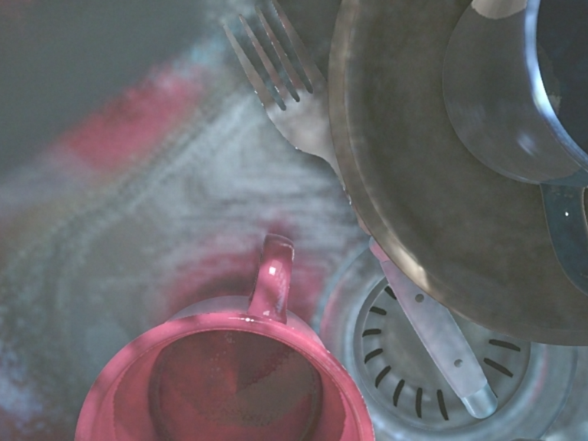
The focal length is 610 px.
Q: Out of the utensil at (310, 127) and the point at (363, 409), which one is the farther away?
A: Between the utensil at (310, 127) and the point at (363, 409), the object deeper in the scene is the utensil at (310, 127).
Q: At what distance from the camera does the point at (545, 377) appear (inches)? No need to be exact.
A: The camera is separated from the point at (545, 377) by 11 inches.
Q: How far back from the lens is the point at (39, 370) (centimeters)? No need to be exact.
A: The point at (39, 370) sits 26 centimeters from the camera.
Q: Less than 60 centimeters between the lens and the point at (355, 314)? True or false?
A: true
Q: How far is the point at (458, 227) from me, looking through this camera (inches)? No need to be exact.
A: The estimated depth of the point at (458, 227) from the camera is 10 inches.
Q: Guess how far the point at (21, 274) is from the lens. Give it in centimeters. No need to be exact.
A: From the lens, the point at (21, 274) is about 25 centimeters away.
